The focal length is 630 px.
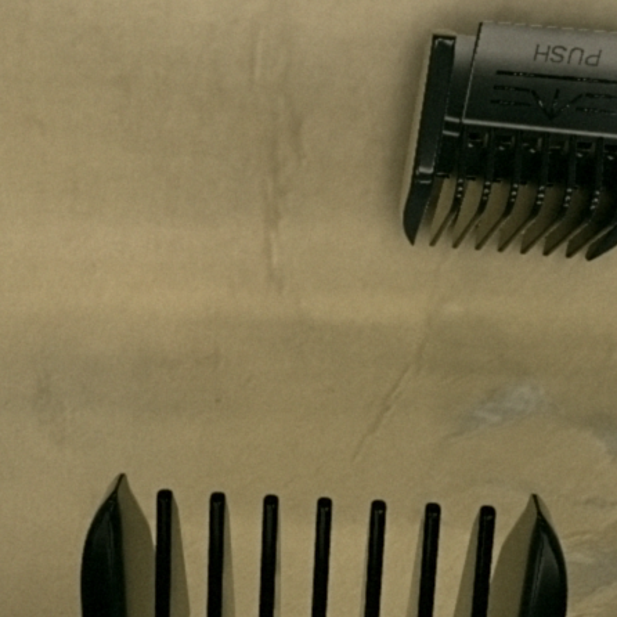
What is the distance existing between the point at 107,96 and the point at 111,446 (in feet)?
0.321

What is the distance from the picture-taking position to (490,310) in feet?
0.496

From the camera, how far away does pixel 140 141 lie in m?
0.132

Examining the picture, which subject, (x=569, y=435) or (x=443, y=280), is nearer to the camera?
(x=443, y=280)

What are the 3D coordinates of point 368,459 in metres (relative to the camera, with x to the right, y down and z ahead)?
(0.017, 0.042, 0.177)

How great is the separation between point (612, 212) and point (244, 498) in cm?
12.6

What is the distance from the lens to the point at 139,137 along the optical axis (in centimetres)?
13.2

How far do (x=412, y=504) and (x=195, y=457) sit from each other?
0.065 metres

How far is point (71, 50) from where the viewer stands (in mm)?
123

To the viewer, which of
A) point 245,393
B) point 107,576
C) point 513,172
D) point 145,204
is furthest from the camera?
point 245,393

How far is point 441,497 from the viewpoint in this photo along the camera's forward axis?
184mm

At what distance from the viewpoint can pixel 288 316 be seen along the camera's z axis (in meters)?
0.154

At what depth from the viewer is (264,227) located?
0.142m

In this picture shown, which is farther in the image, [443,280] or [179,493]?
[179,493]

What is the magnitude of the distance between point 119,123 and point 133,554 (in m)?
0.094

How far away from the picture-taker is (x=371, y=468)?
0.587ft

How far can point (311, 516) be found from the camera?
190 mm

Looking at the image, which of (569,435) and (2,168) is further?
(569,435)

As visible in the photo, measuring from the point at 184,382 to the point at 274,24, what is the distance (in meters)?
0.091

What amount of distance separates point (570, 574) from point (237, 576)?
0.105m

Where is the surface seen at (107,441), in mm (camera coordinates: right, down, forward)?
(-57, 37, 177)

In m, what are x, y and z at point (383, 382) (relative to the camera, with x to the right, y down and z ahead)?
(0.020, 0.019, 0.163)

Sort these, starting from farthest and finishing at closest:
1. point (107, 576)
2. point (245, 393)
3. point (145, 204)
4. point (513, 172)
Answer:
point (245, 393) > point (145, 204) > point (513, 172) > point (107, 576)
